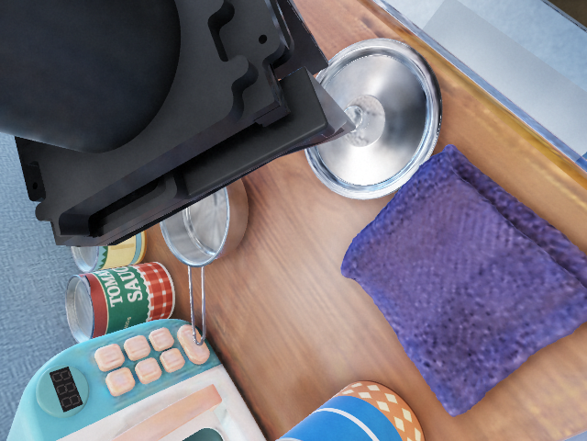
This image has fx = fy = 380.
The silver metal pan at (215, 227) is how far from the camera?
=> 0.346 m
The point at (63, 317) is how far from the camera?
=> 0.423 m
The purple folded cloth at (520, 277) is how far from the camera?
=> 0.186 m
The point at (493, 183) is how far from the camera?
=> 0.196 m
